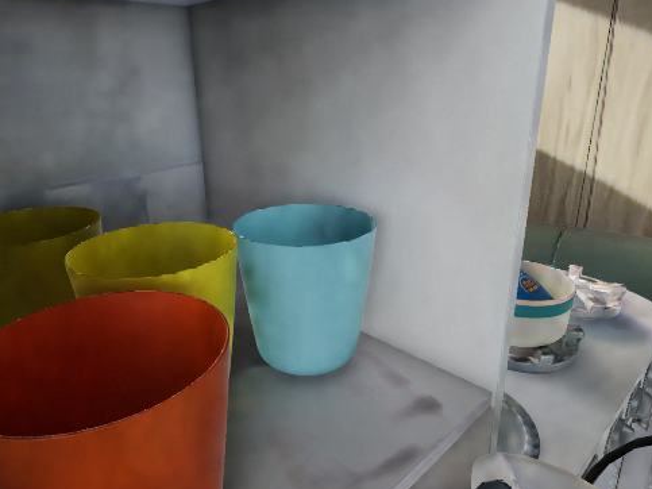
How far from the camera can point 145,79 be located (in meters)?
0.35

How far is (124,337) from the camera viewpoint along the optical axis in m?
0.18

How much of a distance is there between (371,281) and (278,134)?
119mm

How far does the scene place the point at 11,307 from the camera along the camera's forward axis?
240 millimetres

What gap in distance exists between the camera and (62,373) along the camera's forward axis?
0.17 m

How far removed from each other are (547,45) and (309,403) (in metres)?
0.20

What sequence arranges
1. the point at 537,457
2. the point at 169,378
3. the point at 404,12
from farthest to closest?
1. the point at 537,457
2. the point at 404,12
3. the point at 169,378

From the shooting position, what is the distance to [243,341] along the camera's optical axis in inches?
11.87

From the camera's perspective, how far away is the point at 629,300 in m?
0.69

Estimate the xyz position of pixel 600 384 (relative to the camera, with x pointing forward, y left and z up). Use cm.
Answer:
(51.2, -29.0, -14.8)

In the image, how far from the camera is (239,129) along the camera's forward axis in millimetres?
352

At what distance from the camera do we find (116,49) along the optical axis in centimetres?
33.1

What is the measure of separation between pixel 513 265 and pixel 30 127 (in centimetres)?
30.4

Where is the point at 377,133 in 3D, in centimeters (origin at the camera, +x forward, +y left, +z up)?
(26.4, -2.8, 6.2)

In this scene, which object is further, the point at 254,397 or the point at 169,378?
the point at 254,397

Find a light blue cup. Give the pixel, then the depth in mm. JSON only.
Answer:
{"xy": [313, 296], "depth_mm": 236}

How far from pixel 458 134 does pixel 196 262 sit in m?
0.15

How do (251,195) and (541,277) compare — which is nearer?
(251,195)
